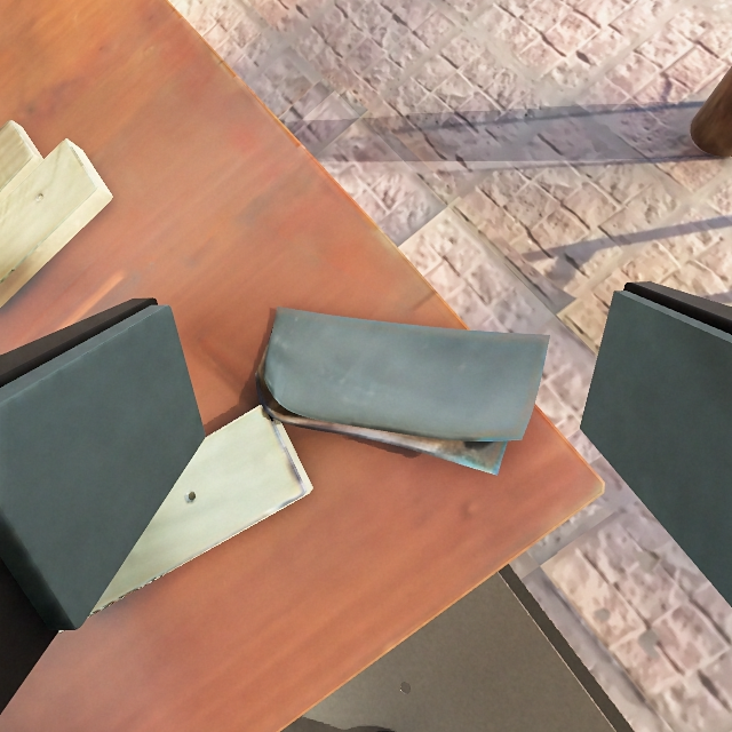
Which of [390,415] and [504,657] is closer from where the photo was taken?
[390,415]

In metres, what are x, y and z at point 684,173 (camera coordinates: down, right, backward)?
(-0.444, 0.734, -0.870)

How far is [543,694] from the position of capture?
0.42 metres

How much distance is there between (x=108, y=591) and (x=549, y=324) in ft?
3.02

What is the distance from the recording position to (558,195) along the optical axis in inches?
36.55

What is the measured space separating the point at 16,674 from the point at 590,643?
103.1 cm

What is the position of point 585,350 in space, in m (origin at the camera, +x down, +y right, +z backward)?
(-0.035, 0.499, -0.860)

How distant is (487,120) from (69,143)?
1.05 metres

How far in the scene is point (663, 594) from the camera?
755 millimetres

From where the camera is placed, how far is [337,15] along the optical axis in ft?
3.84

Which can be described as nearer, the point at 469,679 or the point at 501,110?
the point at 469,679

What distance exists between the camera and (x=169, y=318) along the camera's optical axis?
65mm

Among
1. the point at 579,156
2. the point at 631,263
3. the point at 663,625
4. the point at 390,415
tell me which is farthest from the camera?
the point at 579,156

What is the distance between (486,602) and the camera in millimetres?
453

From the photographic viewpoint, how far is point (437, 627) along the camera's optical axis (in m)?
0.46

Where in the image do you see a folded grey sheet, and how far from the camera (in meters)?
(311, 383), 0.170 meters

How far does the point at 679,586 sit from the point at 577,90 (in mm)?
1159

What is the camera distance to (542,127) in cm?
96.4
